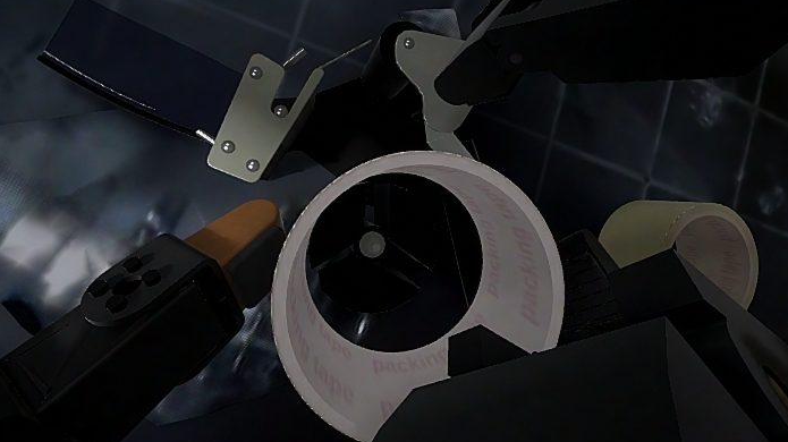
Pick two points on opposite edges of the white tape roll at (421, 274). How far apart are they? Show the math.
True size ~ 8.3 cm
Endpoints: (277, 350), (540, 213)
Apparent size = sqrt((540 - 277)**2 + (350 - 213)**2) = 297 px
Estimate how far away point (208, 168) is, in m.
0.20
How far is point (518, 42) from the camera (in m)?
0.08
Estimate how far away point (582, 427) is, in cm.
1.5
